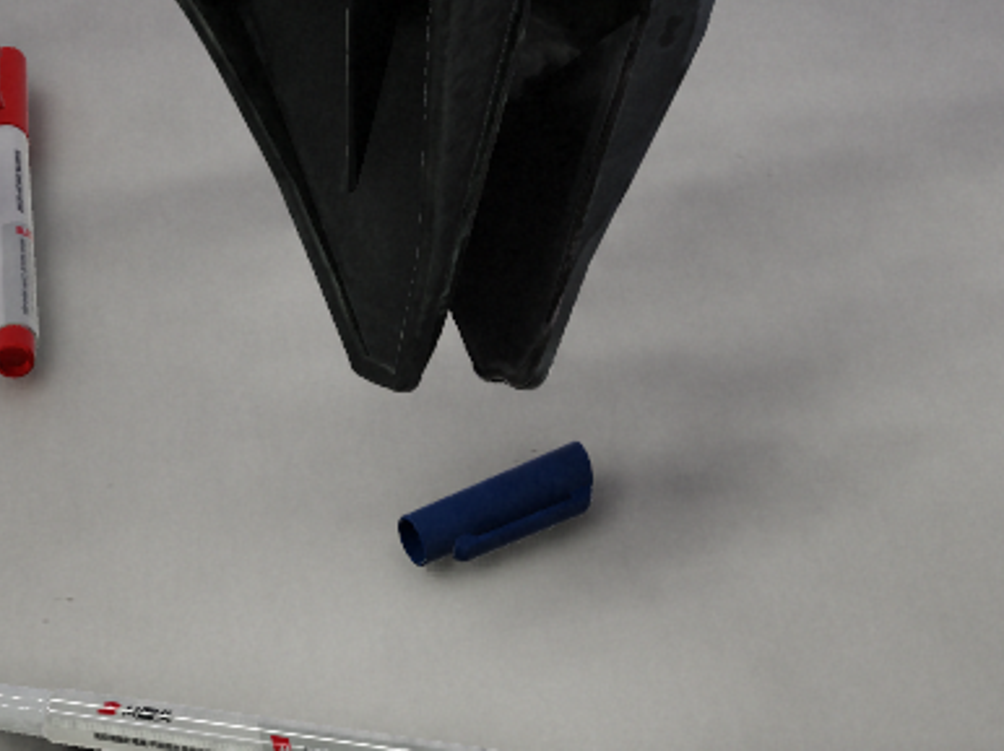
> How wide does the blue pen cap near column 461, row 515 measure?
1. 0.5 inches
2. 1.1 inches
1
> Depth of the blue pen cap near column 461, row 515 from the viewer?
1. 20.2 inches
2. 13.0 inches
3. 31.2 inches
3
> Can u tell how long the blue pen cap near column 461, row 515 is
1. 0.4 inches
2. 0.2 inches
3. 1.6 inches
4. 0.8 inches
3
> Compute the norm of the vector from the red pen cap near column 3, row 107 to the blue pen cap near column 461, row 515.
1. 15.7 inches
2. 4.5 inches
3. 8.4 inches
4. 29.4 inches
3
